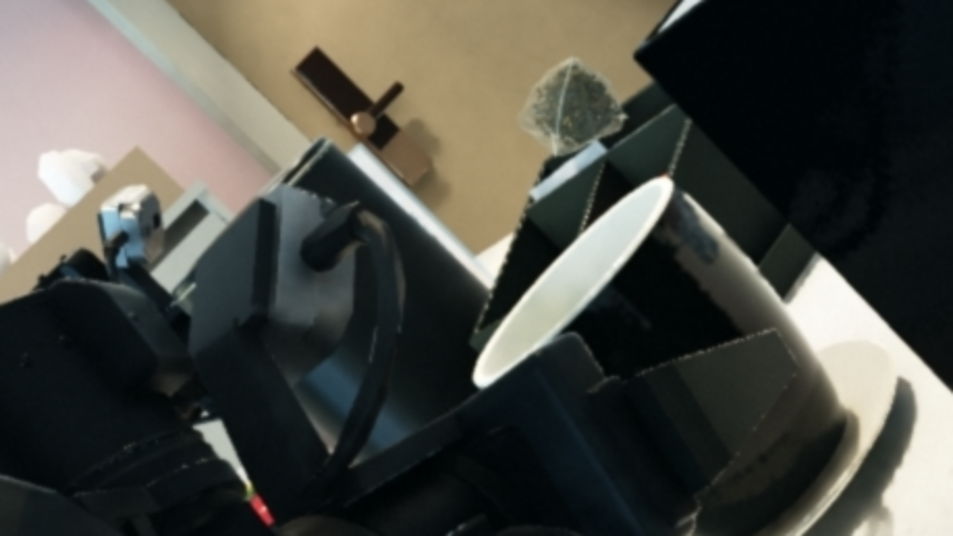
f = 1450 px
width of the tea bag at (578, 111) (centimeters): 4.3
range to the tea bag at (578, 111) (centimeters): 68.4
